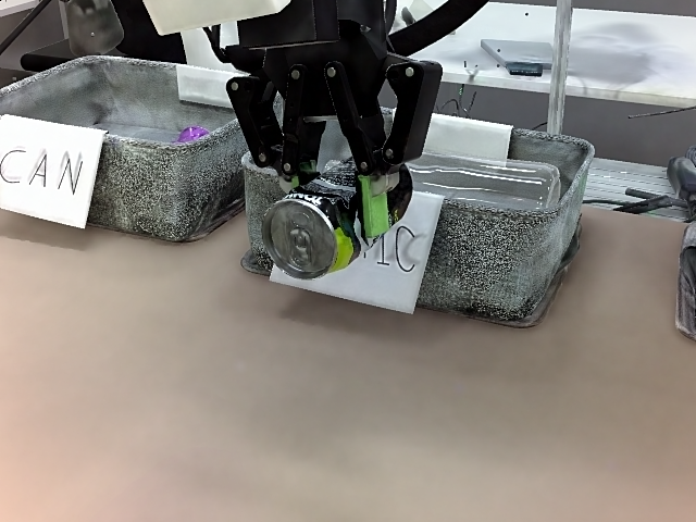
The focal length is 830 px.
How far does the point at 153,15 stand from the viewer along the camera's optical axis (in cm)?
42.1

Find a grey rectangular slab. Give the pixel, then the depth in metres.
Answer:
(521, 49), 1.529 metres

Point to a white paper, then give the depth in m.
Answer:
[45,169], 0.810 m

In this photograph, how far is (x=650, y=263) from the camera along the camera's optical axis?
772 mm

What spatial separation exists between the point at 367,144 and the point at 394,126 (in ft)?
0.070

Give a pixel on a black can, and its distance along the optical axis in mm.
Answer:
(319, 246), 483 mm

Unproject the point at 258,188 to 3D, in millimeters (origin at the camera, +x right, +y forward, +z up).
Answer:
(-78, 726, 63)

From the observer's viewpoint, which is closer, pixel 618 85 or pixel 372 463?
pixel 372 463

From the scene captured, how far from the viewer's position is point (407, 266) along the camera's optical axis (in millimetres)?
655

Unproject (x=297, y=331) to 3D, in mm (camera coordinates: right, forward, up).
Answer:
(-41, 680, -57)

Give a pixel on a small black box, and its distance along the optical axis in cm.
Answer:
(532, 69), 143.1 cm

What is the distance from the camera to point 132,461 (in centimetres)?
54.6

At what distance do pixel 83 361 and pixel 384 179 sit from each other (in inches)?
11.92

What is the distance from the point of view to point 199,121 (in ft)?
3.305

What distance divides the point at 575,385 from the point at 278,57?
0.319 metres

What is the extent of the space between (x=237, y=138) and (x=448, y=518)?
477 mm

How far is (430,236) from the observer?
654 millimetres

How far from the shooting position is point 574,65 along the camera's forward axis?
1.477m

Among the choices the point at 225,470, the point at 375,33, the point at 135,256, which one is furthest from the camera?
the point at 135,256

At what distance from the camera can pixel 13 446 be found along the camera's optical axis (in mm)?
561

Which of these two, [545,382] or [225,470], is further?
[545,382]
